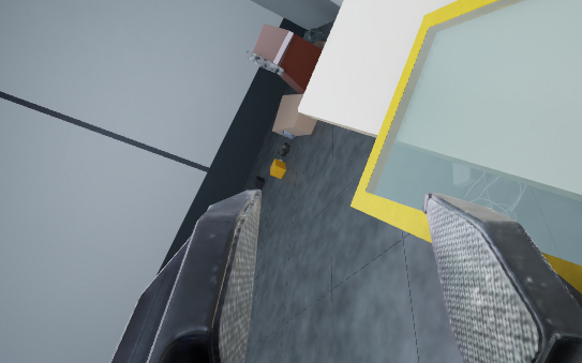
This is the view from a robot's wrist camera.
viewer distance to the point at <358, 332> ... 146.7 cm
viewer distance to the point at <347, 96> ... 26.4 cm
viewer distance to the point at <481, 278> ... 7.1 cm
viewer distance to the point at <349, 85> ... 26.8 cm
